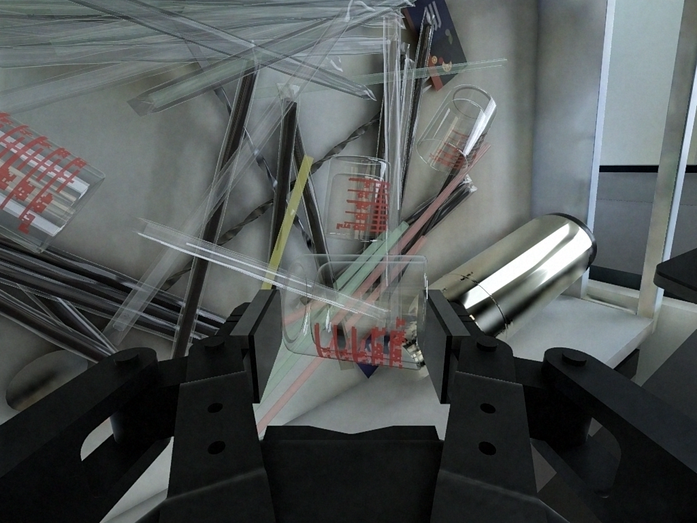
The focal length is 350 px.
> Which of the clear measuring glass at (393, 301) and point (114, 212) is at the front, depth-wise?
The nearer one is the clear measuring glass at (393, 301).
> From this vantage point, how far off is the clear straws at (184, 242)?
Looks like 180 millimeters.
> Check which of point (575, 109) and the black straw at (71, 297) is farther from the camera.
Point (575, 109), it's more distant.
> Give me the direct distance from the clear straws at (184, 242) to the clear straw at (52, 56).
About 88 millimeters.
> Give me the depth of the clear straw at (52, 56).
Depth: 140 millimeters.
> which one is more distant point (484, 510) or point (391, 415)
Point (391, 415) sits farther back.
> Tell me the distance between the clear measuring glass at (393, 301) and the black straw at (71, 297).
About 158 millimeters, straight-line.
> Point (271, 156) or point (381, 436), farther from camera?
Point (271, 156) is the more distant one.
